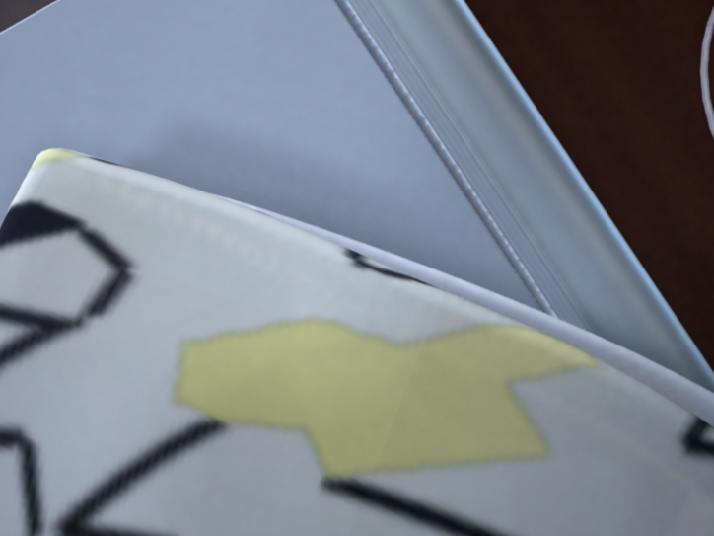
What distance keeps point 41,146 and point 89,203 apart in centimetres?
6.1

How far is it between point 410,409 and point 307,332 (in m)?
0.02

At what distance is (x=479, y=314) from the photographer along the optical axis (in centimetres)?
11.9

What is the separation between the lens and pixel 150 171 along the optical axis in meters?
0.17

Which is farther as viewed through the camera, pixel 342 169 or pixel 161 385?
pixel 342 169

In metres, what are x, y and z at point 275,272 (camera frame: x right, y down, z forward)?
(-0.012, 0.001, 0.120)

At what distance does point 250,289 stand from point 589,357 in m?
0.05

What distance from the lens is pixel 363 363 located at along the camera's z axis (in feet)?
0.40

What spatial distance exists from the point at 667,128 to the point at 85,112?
85.6 cm

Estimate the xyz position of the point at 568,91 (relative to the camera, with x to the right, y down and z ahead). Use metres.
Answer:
(0.240, -0.201, 0.911)

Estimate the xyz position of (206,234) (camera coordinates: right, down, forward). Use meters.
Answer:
(-0.022, -0.005, 0.119)

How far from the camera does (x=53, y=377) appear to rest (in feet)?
0.41

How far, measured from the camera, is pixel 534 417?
0.390 feet

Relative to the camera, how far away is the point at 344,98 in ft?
0.56

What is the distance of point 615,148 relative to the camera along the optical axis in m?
0.91

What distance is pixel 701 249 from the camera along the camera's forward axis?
2.981 feet

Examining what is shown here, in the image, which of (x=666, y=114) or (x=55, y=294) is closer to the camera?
(x=55, y=294)

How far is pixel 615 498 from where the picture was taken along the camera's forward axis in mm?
119

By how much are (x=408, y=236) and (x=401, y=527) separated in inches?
2.67

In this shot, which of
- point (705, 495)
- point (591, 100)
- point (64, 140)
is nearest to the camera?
point (705, 495)

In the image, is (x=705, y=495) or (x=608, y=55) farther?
(x=608, y=55)

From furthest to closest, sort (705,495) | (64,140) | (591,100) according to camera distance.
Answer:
1. (591,100)
2. (64,140)
3. (705,495)

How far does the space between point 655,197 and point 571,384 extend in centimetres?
85.4
